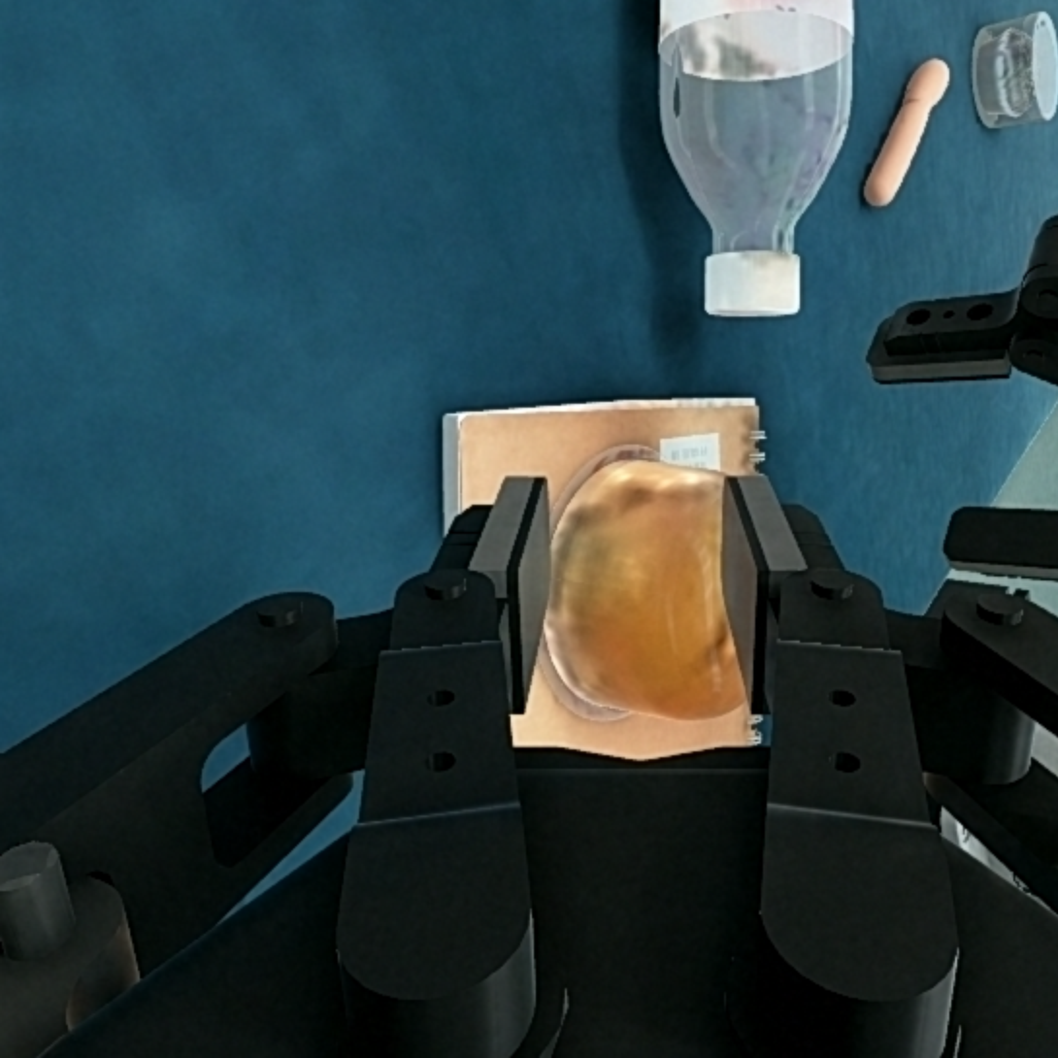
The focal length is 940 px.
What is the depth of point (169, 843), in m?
0.09
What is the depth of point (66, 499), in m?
0.18
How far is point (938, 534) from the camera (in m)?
0.54
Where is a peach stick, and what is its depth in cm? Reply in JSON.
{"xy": [926, 78], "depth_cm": 46.9}
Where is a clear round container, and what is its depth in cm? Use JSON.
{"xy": [1002, 92], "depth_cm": 54.5}
